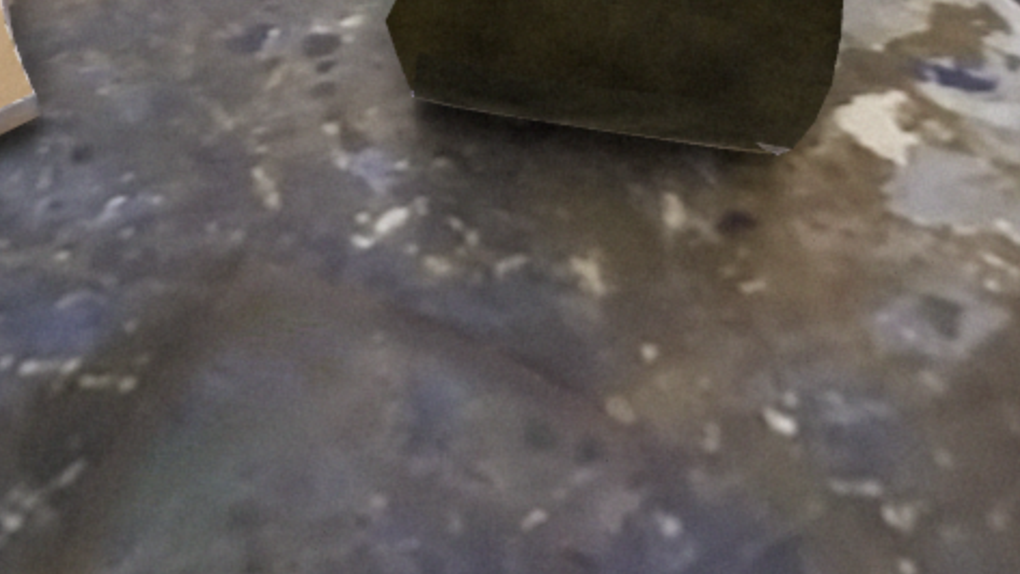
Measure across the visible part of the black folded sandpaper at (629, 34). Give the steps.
Physical size ≈ 8.7 cm
Opposite edges: (394, 1), (836, 64)
Size in the image = √((836 - 394)² + (64 - 1)²) = 446 px
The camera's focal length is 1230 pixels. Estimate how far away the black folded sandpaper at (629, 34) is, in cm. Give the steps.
Depth = focal length · physical size / size in the image = 1230 · 8.7 / 446 = 24.0 cm
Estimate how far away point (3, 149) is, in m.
0.223
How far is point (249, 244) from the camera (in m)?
0.207
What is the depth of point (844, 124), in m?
0.230
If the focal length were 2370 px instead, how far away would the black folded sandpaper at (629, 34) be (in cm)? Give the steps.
Depth = focal length · physical size / size in the image = 2370 · 8.7 / 446 = 46.2 cm
